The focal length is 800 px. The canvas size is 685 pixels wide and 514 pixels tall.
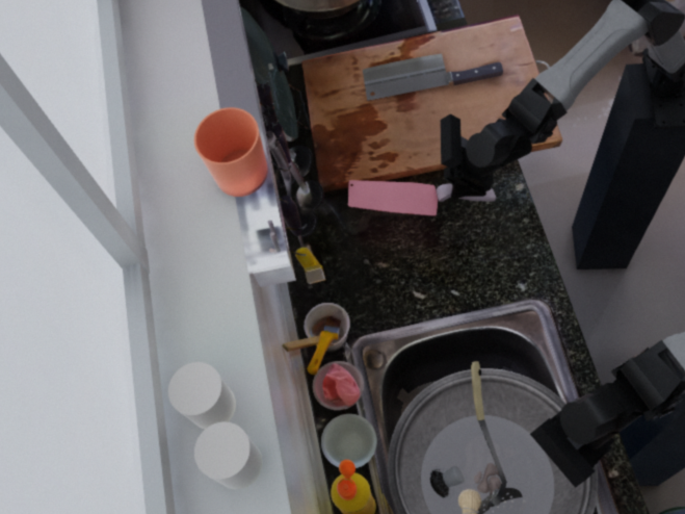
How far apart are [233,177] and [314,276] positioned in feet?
0.639

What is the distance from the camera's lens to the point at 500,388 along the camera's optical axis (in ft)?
4.847

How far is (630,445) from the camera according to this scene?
1793 millimetres

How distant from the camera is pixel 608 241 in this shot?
2.194 meters

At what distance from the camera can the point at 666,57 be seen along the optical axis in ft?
4.879

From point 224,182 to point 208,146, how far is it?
0.063 meters

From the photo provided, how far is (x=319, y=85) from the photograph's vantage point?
175.0cm

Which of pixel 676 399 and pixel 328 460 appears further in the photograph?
pixel 328 460

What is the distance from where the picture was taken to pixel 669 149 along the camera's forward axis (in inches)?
69.78

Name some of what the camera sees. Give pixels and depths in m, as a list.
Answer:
- pink cloth (344, 386): 1.423 m
- metal cleaver (414, 73): 1.732 m
- small white bowl (350, 435): 1.447 m
- pink knife (403, 191): 1.566 m
- orange cup (228, 165): 1.130 m
- yellow dish soap bottle (363, 504): 1.206 m

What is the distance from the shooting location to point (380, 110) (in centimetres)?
170.7

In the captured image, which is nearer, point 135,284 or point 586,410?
point 586,410

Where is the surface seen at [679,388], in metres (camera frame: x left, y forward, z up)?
(-0.436, 1.055, -0.170)

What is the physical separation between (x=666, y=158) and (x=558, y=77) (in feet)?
2.026

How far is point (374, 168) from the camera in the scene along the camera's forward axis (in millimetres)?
1648

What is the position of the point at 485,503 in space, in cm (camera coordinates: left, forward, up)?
(-25.7, 145.6, -44.0)

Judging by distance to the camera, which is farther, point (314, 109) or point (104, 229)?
point (314, 109)

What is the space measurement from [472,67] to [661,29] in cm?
48.5
